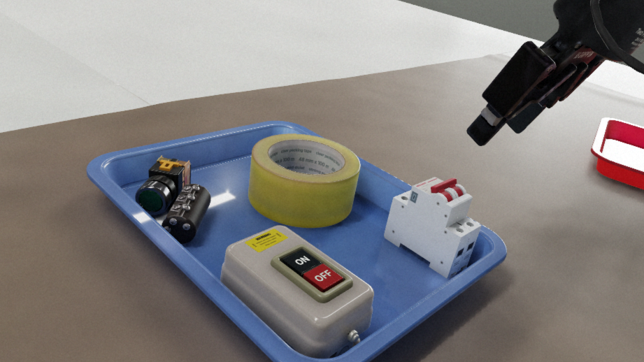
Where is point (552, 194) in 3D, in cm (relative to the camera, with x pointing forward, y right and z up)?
(66.9, 31.1, -1.8)

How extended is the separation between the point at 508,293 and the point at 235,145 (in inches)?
13.22

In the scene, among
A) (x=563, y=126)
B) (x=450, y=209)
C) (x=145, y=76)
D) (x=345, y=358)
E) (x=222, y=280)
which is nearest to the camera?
(x=345, y=358)

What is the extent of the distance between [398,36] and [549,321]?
46.92 inches

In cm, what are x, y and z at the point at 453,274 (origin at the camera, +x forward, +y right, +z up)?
(45.1, 11.9, -8.5)

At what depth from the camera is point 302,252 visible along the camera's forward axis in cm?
35.7

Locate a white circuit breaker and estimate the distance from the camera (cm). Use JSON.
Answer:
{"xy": [429, 210], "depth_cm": 44.4}

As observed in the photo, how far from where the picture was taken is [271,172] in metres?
0.469

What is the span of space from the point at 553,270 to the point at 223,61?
27.84 inches

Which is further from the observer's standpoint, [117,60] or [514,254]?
[117,60]

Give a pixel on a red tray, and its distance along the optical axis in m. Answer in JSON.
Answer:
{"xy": [621, 148], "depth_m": 0.883}

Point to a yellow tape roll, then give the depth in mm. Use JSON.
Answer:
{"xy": [280, 162], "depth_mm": 545}

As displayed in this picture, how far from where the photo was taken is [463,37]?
1661 mm

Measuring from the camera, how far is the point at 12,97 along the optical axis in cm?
66.6

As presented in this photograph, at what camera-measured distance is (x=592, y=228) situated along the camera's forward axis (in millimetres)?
602

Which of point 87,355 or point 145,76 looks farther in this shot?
point 145,76

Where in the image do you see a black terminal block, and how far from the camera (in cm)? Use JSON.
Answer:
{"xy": [178, 222], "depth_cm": 42.4}

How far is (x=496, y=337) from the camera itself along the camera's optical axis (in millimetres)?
395

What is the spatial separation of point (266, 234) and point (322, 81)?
1.986ft

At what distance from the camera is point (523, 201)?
2.086 feet

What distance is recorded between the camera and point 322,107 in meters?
0.817
